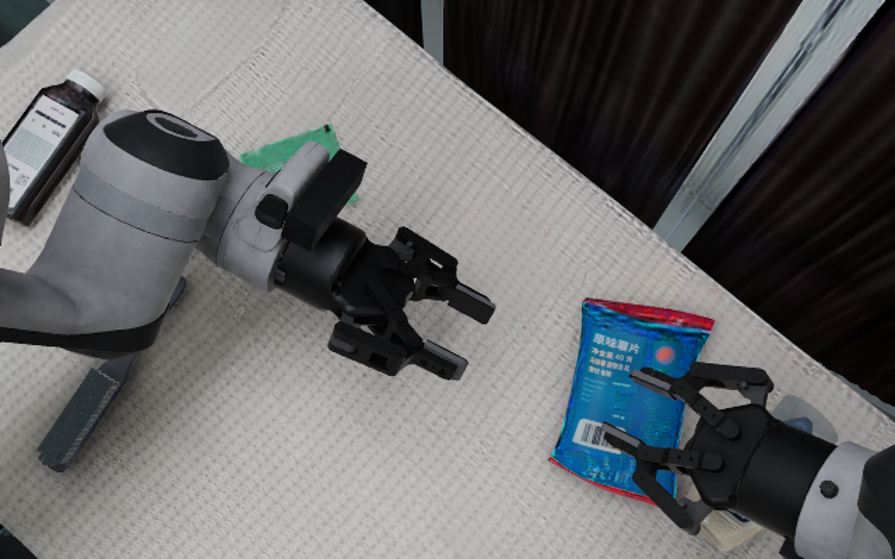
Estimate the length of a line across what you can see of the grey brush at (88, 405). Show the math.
Actual size ~ 3.6 cm
Edge pixels: (72, 395), (104, 416)
Size in pixels = sqrt((104 - 72)**2 + (416 - 395)**2) = 38 px
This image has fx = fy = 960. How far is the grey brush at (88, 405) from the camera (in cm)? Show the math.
Distance = focal length * actual size / size in pixels = 960 * 3.6 / 38 = 90.9 cm
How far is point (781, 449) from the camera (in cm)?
66.7
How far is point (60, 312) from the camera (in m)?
0.631
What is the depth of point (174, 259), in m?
0.688
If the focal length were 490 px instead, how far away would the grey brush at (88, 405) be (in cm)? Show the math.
Distance = focal length * actual size / size in pixels = 490 * 3.6 / 38 = 46.4 cm
